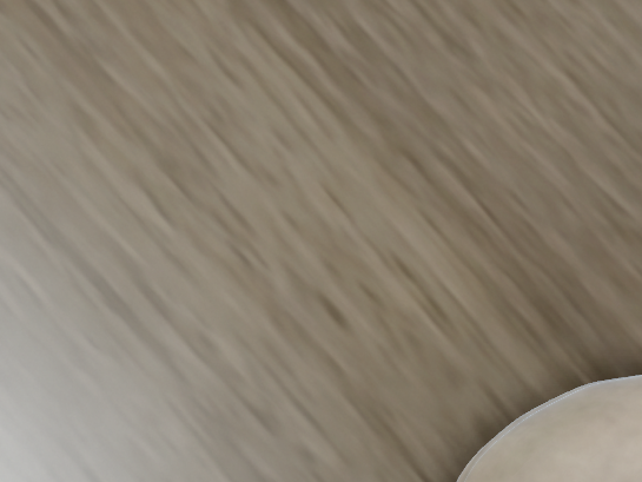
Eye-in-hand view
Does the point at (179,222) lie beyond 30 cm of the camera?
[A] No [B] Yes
A
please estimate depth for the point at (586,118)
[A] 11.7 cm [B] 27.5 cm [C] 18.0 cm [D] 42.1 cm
C
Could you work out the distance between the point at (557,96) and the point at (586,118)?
0.5 cm
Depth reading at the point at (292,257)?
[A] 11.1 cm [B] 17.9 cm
B
